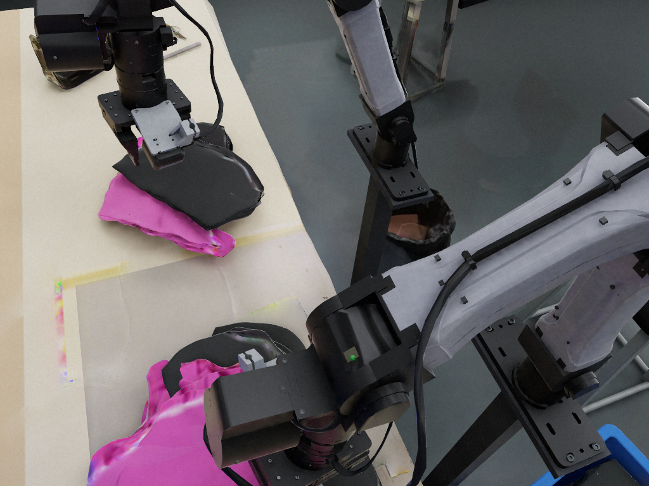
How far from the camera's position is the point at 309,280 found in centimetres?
76.6

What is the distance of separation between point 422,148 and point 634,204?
1879 millimetres

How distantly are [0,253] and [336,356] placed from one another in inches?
26.05

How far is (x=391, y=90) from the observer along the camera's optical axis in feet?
2.501

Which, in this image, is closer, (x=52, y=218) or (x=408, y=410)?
(x=52, y=218)

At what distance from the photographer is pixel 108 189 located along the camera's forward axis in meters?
0.835

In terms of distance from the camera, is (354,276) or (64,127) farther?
(354,276)

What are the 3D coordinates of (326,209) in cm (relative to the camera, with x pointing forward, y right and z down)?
(186.3, 0.6, -12.6)

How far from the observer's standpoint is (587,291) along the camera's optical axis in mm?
446

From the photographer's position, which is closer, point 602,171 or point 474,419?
point 602,171

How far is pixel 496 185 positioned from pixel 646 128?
1780mm

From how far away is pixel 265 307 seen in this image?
0.730 m

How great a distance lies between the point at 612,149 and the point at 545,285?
0.093 metres

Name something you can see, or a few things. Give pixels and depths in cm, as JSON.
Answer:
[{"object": "metal-legged furniture", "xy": [409, 18], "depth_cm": 200.4}]

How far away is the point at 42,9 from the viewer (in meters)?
0.524

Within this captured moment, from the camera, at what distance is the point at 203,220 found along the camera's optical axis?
2.406 feet

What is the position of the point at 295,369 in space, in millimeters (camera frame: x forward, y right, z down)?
(364, -21, 92)

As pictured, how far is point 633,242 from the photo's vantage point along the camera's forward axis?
12.03 inches
